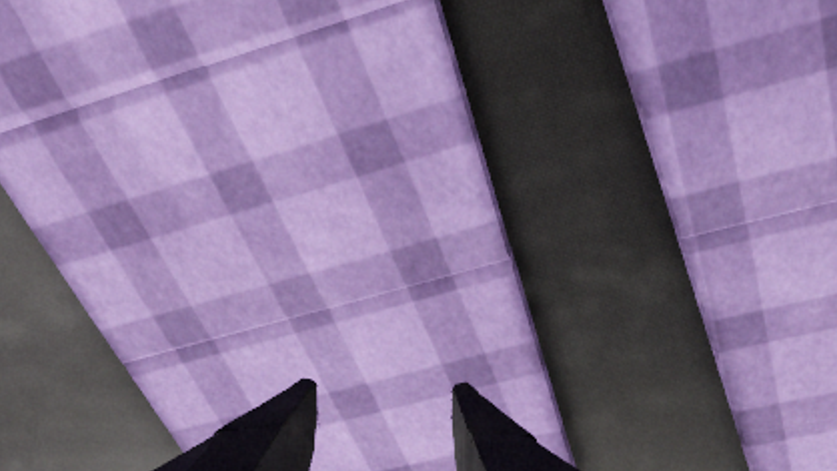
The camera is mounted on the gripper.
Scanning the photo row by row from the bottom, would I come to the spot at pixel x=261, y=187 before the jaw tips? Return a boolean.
false

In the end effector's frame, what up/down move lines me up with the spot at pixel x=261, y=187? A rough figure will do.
3 centimetres up

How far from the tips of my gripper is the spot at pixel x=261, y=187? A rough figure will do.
around 8 centimetres

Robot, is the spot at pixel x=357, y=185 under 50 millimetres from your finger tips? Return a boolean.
false

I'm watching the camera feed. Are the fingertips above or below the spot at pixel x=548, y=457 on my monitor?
above

